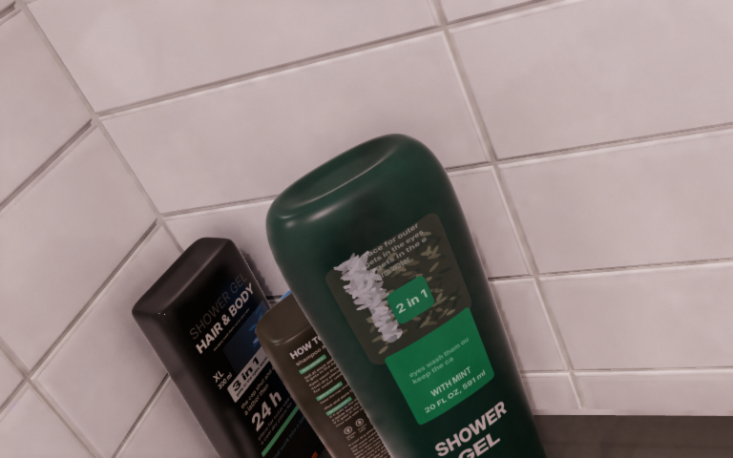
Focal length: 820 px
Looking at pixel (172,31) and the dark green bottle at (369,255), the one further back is pixel (172,31).
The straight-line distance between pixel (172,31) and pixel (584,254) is 24 cm.
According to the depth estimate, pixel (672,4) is 32 cm from the camera.
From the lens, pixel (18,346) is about 41 cm away.
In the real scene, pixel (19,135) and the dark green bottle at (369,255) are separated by 21 cm, point to point.
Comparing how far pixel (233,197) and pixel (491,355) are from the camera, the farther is pixel (233,197).
